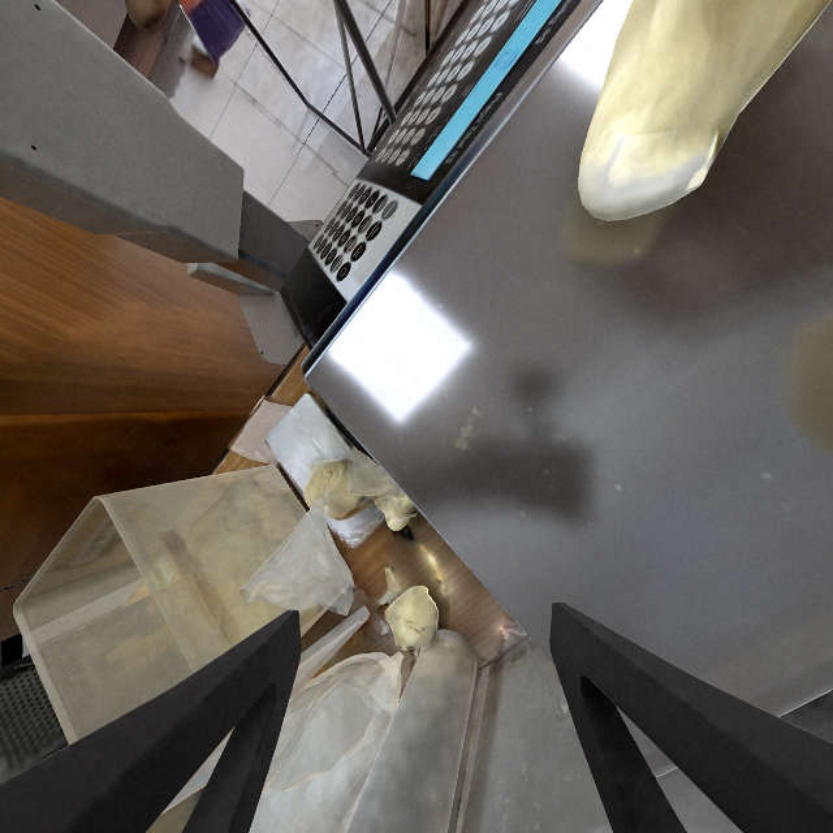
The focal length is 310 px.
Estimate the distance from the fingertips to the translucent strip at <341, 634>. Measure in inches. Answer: Around 12.2 in, I'd say.
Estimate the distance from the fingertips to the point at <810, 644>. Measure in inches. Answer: Around 5.9 in, I'd say.
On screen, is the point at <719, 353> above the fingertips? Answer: Yes.
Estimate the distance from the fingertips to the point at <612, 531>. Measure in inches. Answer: Around 3.8 in, I'd say.
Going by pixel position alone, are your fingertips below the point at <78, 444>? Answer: Yes.
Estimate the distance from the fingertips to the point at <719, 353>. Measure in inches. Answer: Around 5.7 in, I'd say.
